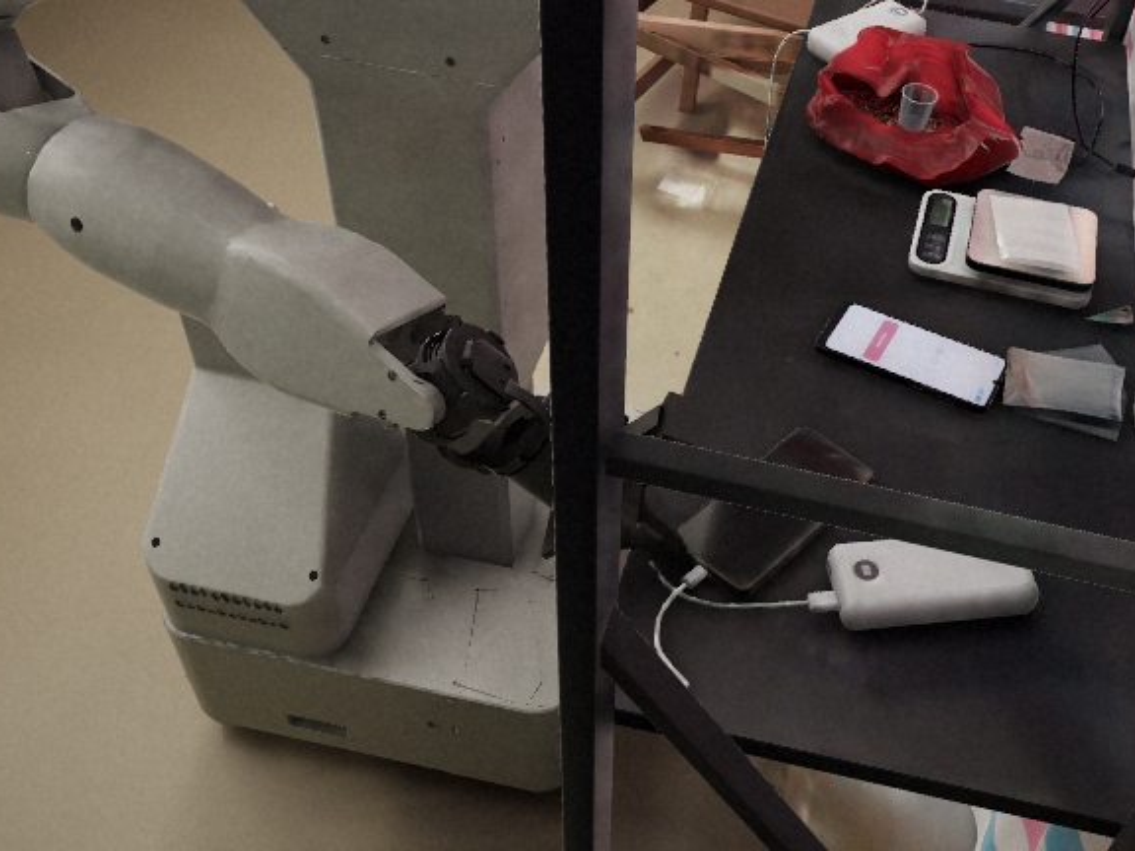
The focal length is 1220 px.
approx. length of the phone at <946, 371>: 0.16m.
